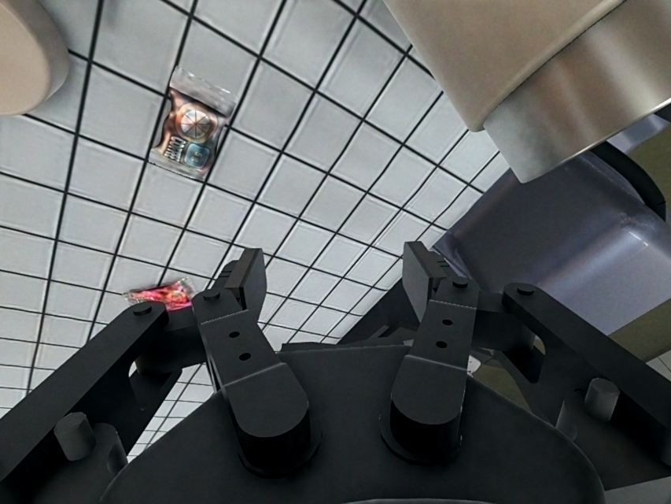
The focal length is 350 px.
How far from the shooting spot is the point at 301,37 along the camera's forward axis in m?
0.202

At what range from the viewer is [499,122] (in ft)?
0.284

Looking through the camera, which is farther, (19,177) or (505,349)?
(19,177)

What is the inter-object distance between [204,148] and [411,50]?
5.71 inches

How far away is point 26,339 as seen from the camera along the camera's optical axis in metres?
0.339

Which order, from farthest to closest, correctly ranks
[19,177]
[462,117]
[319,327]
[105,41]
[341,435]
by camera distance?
[319,327]
[19,177]
[105,41]
[462,117]
[341,435]

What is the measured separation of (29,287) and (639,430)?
387 mm

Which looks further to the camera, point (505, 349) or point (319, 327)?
point (319, 327)

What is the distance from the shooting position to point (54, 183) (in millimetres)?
240

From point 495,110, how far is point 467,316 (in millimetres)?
52

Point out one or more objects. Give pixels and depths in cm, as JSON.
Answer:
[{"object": "brown wrapped candy", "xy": [181, 146], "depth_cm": 22.8}]

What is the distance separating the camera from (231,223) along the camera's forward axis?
28.5 cm

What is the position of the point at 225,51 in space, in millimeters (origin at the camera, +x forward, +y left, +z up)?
(202, 62, 114)

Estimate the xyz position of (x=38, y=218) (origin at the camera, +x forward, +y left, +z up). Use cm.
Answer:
(25.5, 20.9, 2.4)

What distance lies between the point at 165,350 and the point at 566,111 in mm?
118

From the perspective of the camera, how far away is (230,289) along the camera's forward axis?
117 millimetres

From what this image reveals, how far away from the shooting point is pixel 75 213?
257 mm

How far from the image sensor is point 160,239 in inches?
11.22
